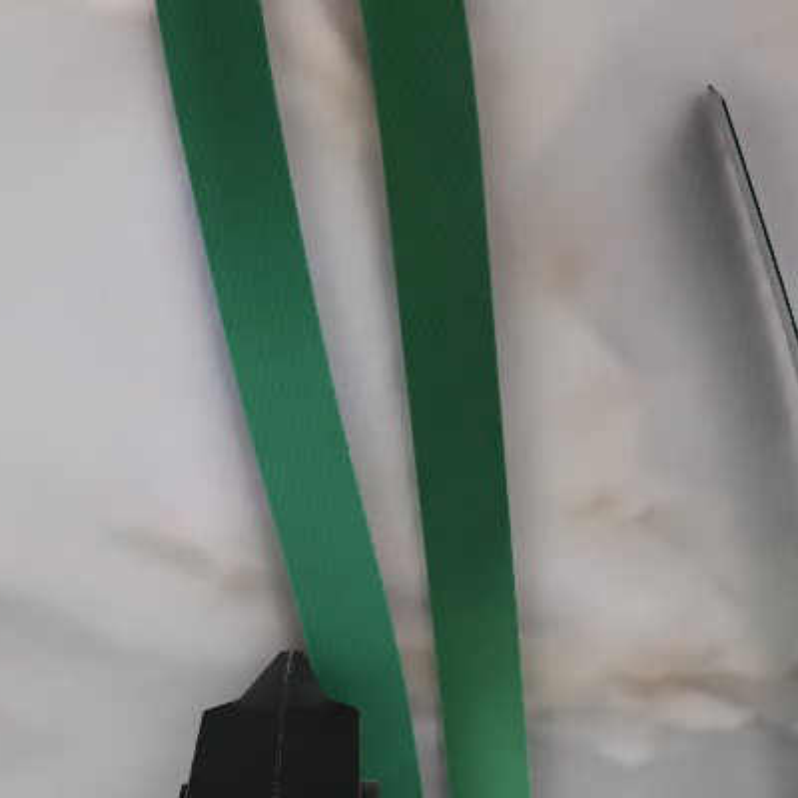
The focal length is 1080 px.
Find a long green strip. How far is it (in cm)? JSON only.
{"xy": [431, 158], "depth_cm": 16.5}
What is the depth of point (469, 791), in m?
0.21
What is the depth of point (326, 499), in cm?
18.6
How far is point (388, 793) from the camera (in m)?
0.20
